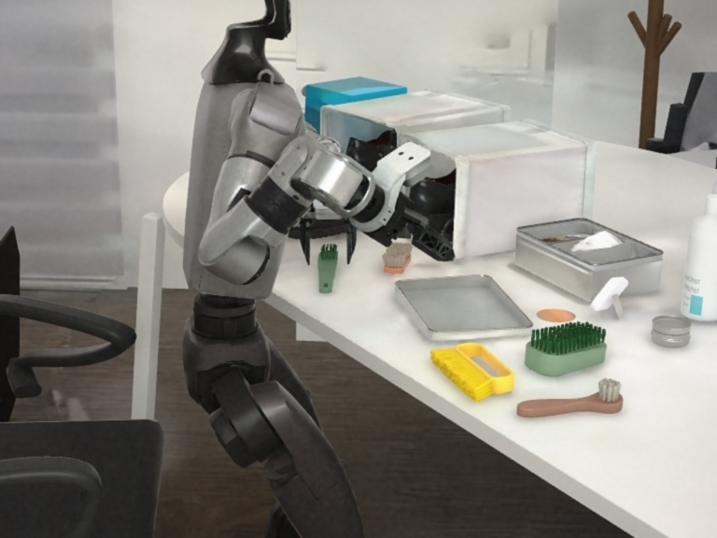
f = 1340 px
Query: What is the distance between the green scrub brush at (544, 358) and the green handled brush at (329, 275), measured point to point (feet)?
Result: 1.6 feet
Query: How far does the white crumpled tissue at (600, 240) lie from the point of view of this shot (feet)?
Result: 7.1 feet
Query: The yellow plastic scrub brush at (473, 385) or the shallow grey tray at (480, 296): which one is farther away from the camera?
Result: the shallow grey tray
Query: From the camera, how far is the wooden coat stand at (658, 24) (feet)?
Result: 11.2 feet
Query: What's the difference between how far the surface at (436, 104) is and how far the green scrub brush at (544, 358) is from the camera (feet)?
Result: 2.8 feet
Query: Quick one: depth of the surface at (74, 440) (feet)?
Result: 7.6 feet
Query: Less than 5 feet between the lens and the green handled brush at (329, 275)?
Result: no
